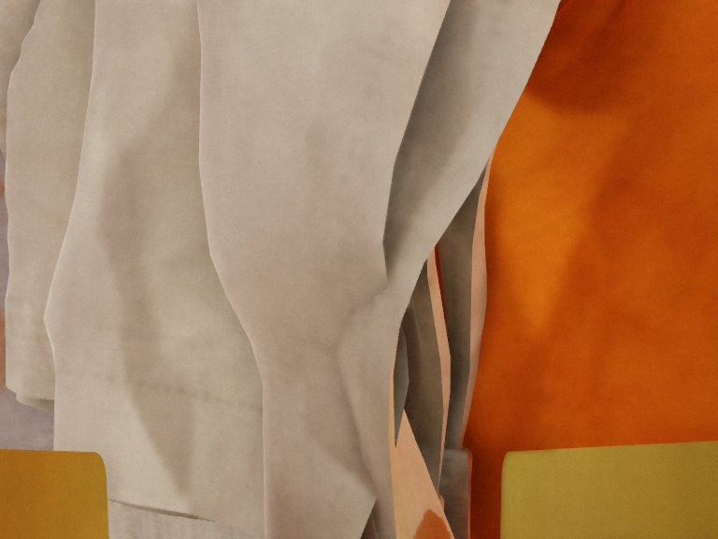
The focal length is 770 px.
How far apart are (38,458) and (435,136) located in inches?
2.25

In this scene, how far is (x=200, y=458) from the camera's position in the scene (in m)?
0.146

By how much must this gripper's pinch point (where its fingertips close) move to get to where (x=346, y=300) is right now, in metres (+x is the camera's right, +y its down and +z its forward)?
(0.005, -0.026, -0.003)

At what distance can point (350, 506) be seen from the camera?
92 mm

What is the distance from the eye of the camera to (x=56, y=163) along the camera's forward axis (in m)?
0.231

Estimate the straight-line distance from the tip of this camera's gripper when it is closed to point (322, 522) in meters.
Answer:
0.003

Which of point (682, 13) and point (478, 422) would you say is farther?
point (478, 422)

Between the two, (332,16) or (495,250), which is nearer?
(332,16)

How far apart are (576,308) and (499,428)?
26 millimetres

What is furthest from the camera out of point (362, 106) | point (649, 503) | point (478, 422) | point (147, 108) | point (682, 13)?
point (147, 108)

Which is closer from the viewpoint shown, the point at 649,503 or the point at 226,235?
the point at 649,503

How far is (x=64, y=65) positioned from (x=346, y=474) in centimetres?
17.0

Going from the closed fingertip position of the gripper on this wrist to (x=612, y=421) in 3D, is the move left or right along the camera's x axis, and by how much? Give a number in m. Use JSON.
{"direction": "right", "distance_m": 0.045}

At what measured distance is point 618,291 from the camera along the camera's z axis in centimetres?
11.8

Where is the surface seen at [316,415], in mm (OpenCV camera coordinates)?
(-6, 19, 101)

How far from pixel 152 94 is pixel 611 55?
0.090m

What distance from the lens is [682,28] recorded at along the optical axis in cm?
11.1

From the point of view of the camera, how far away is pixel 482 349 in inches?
5.05

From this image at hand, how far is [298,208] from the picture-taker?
0.093 meters

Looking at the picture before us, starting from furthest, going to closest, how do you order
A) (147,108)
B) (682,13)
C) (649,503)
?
(147,108), (682,13), (649,503)

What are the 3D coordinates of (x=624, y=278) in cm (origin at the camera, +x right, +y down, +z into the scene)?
(4.1, 0.1, 11.8)

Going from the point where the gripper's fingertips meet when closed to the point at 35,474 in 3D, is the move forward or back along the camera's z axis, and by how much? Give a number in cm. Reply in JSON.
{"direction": "back", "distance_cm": 1.9}

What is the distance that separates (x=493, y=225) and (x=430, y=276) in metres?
0.020

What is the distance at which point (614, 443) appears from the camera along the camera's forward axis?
0.115 m

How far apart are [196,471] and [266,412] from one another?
0.136 feet

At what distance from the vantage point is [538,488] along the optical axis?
0.078m

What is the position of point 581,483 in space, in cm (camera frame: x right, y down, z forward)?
(1.9, 1.8, 6.5)
